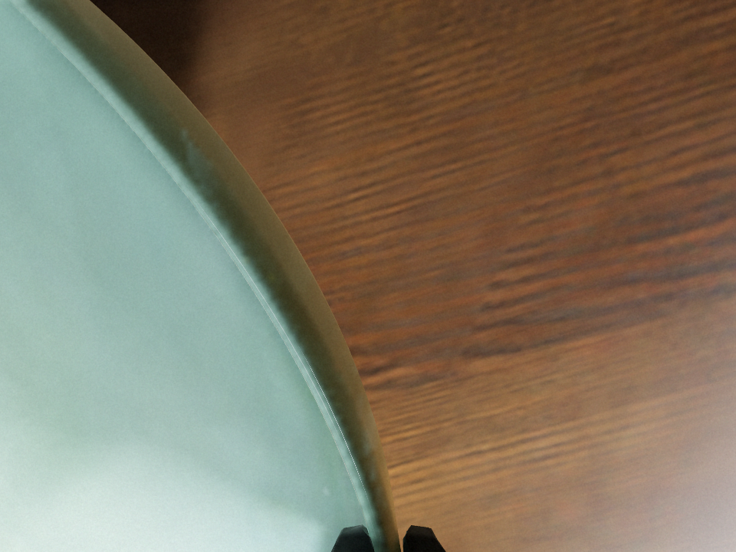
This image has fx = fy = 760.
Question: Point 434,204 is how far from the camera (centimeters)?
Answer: 19.4 cm.

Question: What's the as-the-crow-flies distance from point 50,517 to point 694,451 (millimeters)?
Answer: 157 mm.

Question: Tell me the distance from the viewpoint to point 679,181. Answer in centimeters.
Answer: 18.6 cm.

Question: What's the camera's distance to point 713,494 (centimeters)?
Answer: 20.2 cm.

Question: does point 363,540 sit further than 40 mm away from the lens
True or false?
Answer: True.

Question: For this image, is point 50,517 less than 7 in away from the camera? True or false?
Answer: True.

